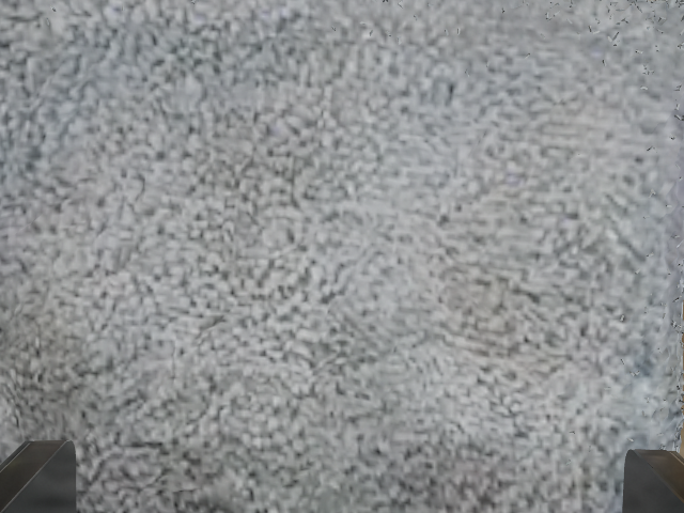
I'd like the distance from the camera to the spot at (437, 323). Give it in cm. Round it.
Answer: It's about 20 cm away.
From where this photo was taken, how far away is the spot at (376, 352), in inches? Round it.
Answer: Estimated at 8 in.
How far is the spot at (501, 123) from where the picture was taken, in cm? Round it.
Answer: Its depth is about 19 cm.
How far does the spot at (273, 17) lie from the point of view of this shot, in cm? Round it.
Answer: About 18 cm from the camera.
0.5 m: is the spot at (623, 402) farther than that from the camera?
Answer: no
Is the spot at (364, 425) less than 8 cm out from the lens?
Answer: no
